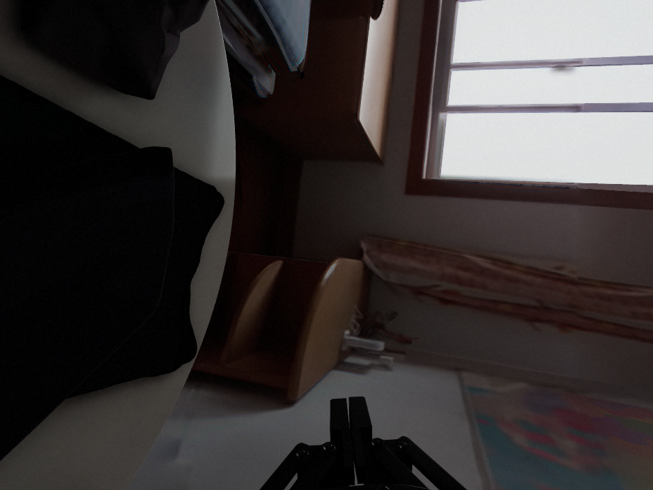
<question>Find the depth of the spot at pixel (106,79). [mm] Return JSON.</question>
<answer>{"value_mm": 311}</answer>
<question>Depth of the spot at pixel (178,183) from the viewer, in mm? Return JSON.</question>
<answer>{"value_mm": 401}</answer>
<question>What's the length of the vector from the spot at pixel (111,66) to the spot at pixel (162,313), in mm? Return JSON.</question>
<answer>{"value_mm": 236}</answer>
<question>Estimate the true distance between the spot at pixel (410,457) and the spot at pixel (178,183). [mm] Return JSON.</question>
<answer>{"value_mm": 361}</answer>
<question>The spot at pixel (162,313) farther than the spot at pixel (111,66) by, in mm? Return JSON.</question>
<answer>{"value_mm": 88}</answer>
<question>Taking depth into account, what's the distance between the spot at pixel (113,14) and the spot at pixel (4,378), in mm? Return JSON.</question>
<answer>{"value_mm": 266}</answer>
